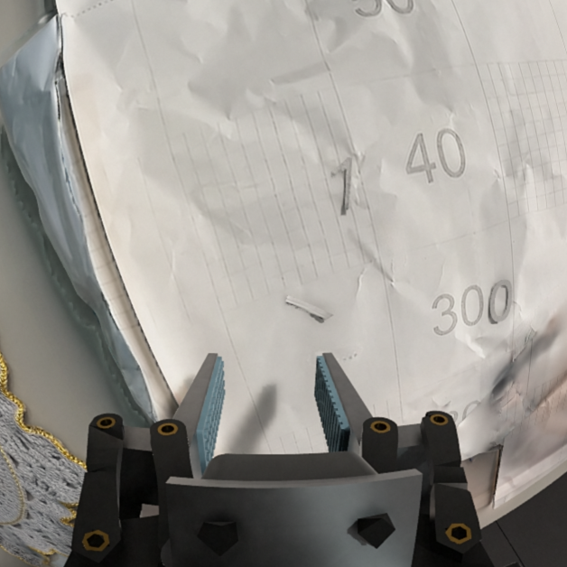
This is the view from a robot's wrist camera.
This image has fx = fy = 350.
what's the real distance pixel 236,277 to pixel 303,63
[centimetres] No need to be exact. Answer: approx. 13 centimetres
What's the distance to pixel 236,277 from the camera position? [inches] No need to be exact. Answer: approx. 8 inches
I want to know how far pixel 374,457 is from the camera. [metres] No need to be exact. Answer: approx. 0.08 metres
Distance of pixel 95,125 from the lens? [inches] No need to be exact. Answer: approx. 6 inches
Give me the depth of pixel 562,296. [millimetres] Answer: approx. 220 millimetres
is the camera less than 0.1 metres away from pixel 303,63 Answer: no
